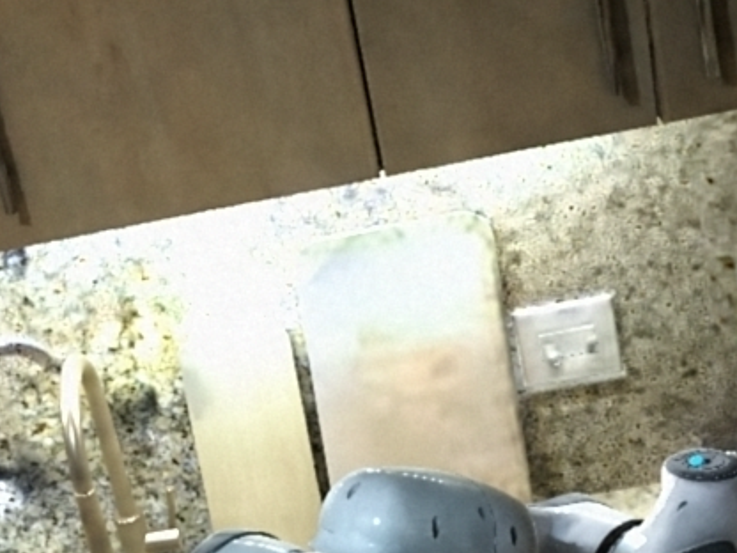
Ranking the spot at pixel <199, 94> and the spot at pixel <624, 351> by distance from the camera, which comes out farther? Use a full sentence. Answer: Comparing the spot at pixel <624, 351> and the spot at pixel <199, 94>, the more distant object is the spot at pixel <624, 351>.
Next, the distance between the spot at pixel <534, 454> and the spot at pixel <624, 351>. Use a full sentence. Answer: In the real scene, the spot at pixel <534, 454> and the spot at pixel <624, 351> are separated by 0.17 meters, point to point.
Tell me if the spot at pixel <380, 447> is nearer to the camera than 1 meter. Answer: no
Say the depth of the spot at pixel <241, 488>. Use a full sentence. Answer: The distance from the camera to the spot at pixel <241, 488> is 2.26 meters.
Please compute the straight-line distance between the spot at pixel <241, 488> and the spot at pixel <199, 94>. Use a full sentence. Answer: The segment joining the spot at pixel <241, 488> and the spot at pixel <199, 94> has a length of 0.65 meters.
